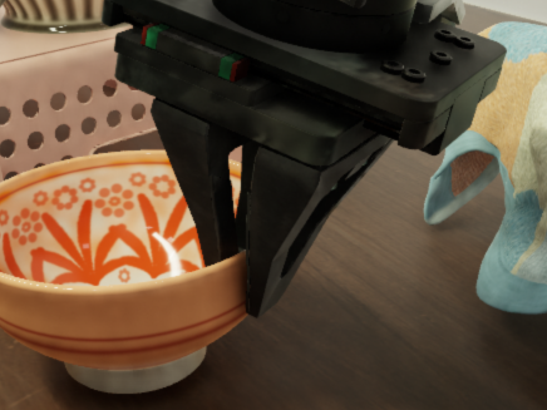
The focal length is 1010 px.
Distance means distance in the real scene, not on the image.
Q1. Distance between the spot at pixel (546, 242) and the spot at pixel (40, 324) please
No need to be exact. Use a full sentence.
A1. In the real scene, the spot at pixel (546, 242) and the spot at pixel (40, 324) are separated by 0.18 m, point to point.

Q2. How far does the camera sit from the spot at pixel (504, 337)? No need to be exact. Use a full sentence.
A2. The spot at pixel (504, 337) has a depth from the camera of 0.39 m.

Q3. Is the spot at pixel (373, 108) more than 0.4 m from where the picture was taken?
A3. no

